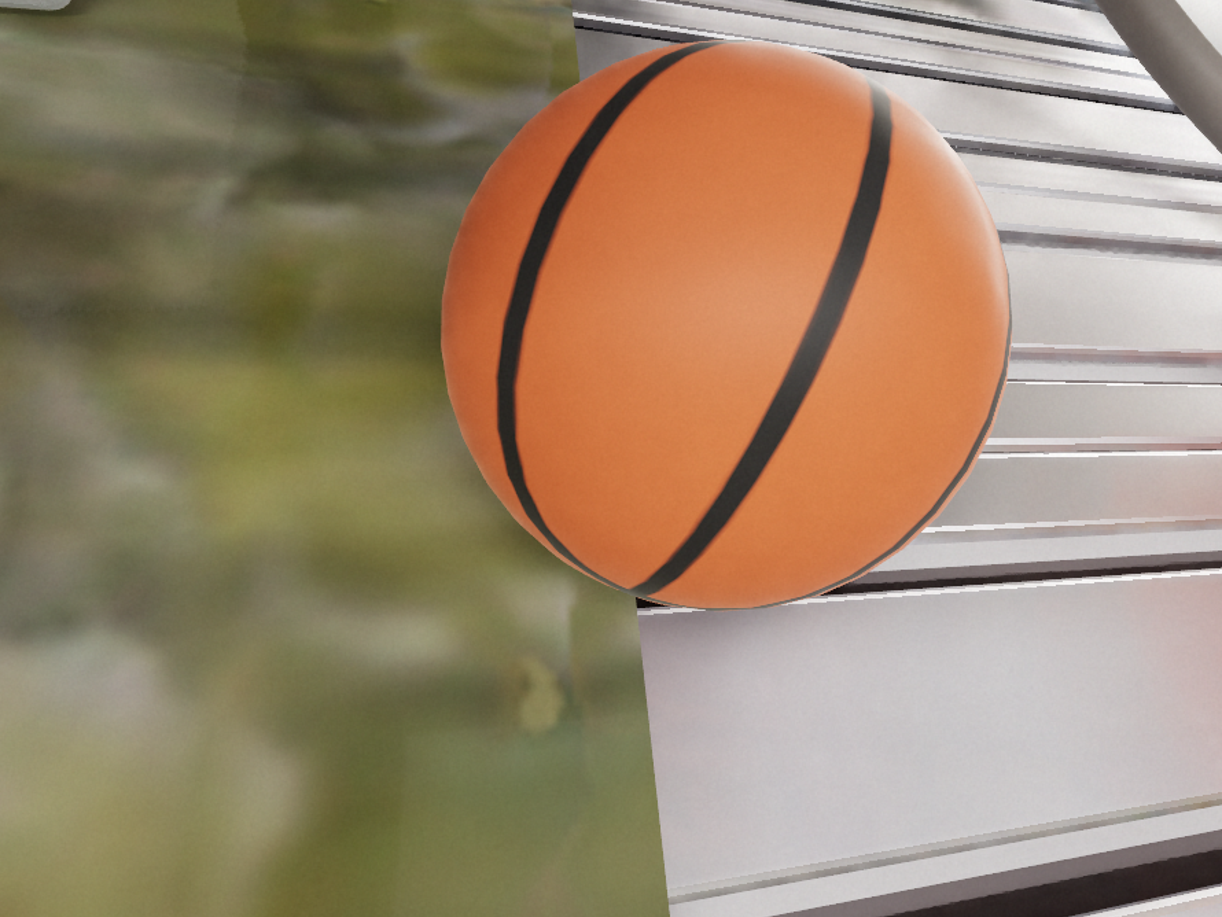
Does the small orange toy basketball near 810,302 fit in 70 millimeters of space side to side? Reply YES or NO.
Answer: YES
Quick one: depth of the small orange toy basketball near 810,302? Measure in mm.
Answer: The small orange toy basketball near 810,302 appears at a camera distance of 49 millimeters.
